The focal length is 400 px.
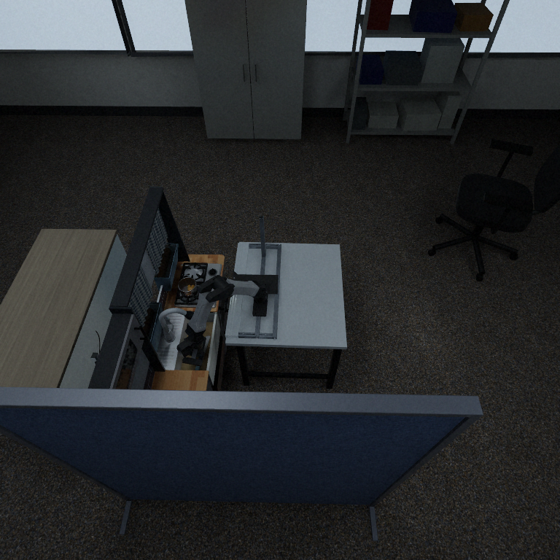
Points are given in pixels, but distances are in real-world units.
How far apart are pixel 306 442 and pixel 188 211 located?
2507 mm

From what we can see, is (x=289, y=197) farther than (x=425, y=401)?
Yes

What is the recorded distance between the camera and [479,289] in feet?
9.055

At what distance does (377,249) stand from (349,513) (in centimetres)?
176.9

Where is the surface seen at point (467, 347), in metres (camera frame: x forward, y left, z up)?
(2.485, -1.172, -0.423)

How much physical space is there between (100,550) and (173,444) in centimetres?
117.7

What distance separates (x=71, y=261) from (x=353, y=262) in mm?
1835

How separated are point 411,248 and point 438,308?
1.805 ft

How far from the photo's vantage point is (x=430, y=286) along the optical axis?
277.7cm

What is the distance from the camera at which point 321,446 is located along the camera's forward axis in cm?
113.7

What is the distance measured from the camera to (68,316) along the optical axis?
5.964 ft

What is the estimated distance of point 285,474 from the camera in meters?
1.433

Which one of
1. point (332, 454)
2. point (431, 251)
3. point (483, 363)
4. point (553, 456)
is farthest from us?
point (431, 251)

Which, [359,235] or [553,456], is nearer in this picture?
[553,456]

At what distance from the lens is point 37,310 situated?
183.8cm

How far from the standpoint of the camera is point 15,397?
918 mm

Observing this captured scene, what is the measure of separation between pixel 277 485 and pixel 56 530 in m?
1.159

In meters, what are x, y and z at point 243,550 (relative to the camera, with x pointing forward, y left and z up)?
(1.847, 0.168, -1.262)

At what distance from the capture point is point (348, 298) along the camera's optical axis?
271.5 cm

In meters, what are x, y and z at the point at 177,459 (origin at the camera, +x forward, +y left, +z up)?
(1.288, 0.333, -0.581)

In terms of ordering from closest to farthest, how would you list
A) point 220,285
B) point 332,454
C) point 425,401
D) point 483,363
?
point 425,401
point 332,454
point 220,285
point 483,363

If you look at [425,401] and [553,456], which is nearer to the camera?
[425,401]

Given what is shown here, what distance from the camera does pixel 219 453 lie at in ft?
4.021
